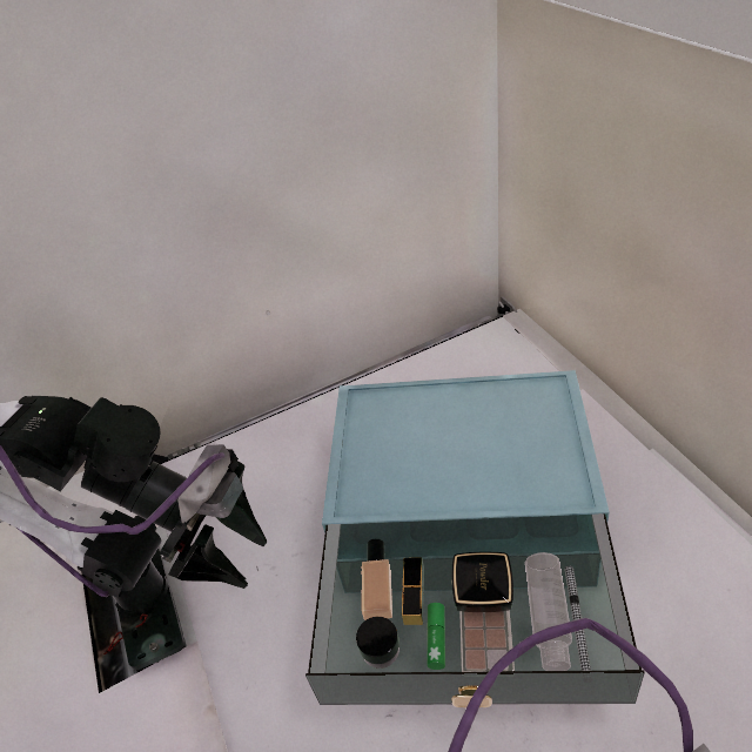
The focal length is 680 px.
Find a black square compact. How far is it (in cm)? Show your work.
Location: (484, 575)
Endpoints: (452, 582), (513, 582)
Apparent size = 513 - 452 = 61 px
Physical size ≈ 6.7 cm
Distance = focal length × physical size / apparent size = 680 × 6.7 / 61 = 74.7 cm
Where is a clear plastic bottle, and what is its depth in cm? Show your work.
Location: (538, 588)
Endpoints: (529, 594), (563, 588)
Apparent size = √((563 - 529)² + (594 - 588)²) = 35 px
Physical size ≈ 3.8 cm
Distance = focal length × physical size / apparent size = 680 × 3.8 / 35 = 73.8 cm
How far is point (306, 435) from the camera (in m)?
1.127
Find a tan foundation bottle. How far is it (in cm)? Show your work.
Location: (373, 593)
Endpoints: (361, 589), (391, 589)
Apparent size = 391 - 361 = 30 px
Physical size ≈ 3.4 cm
Distance = focal length × physical size / apparent size = 680 × 3.4 / 30 = 77.1 cm
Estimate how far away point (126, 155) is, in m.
0.868
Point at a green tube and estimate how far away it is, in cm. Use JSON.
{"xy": [435, 652], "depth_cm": 72.0}
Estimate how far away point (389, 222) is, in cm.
112.0
